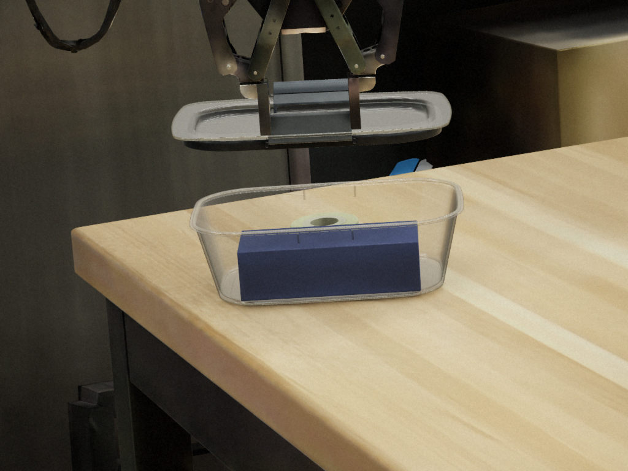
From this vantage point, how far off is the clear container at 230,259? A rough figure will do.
1.7 metres
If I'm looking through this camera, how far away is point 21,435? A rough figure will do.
2.2 metres
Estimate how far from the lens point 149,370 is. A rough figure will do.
1.9 metres
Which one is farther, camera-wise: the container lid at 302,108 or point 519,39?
point 519,39
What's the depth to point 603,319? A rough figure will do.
1.6 metres
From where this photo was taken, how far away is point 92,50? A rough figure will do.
2.2 metres
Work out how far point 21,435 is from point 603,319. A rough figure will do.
0.8 metres
